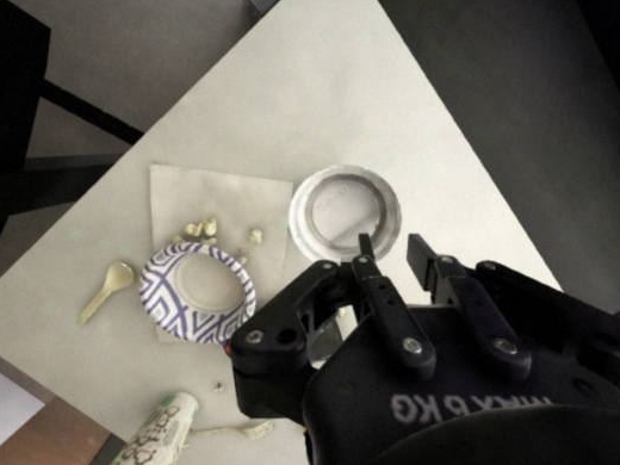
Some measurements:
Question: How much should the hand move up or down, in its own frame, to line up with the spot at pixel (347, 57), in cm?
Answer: 17 up

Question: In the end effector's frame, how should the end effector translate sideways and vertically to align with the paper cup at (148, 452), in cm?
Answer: 29 left, then 33 down

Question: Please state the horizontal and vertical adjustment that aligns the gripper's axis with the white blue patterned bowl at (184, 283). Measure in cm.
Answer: 26 left, then 13 down

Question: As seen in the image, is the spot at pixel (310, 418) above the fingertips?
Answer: no

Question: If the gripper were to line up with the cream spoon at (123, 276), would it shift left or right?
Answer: left

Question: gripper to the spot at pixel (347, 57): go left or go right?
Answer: left

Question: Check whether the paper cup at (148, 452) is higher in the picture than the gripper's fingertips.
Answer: no

